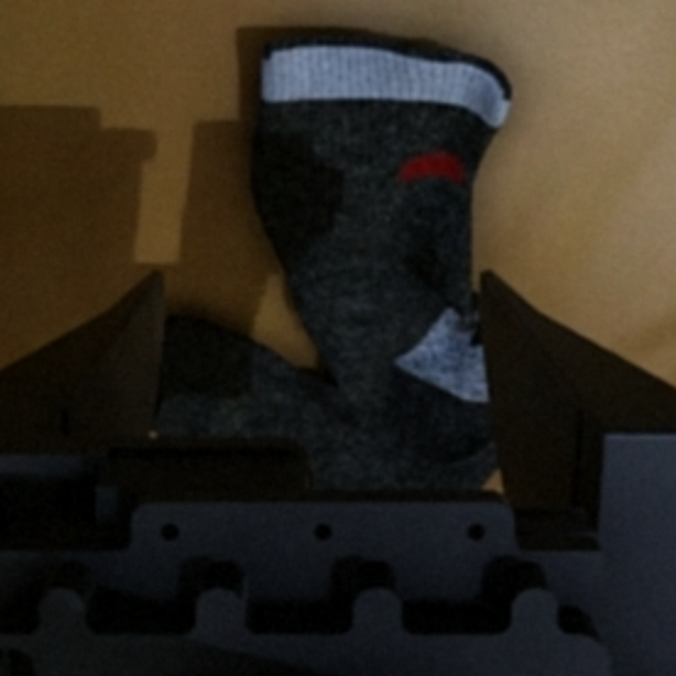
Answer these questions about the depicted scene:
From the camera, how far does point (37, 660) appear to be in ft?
0.401

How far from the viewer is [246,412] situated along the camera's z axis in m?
0.329

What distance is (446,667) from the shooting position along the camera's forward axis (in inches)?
4.87

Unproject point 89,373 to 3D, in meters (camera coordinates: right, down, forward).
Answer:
(-0.043, 0.005, 0.156)

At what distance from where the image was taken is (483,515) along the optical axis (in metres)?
0.122

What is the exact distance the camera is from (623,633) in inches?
5.97

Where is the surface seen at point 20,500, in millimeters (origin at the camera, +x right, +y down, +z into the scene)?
(-47, 23, 136)

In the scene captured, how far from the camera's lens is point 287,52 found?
22.5 cm

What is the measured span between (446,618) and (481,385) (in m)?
0.184

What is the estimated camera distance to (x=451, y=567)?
12.5 centimetres

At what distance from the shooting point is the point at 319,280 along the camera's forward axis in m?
0.283

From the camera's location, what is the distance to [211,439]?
0.135 m

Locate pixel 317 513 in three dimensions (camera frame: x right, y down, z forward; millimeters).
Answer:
(-3, 22, 121)
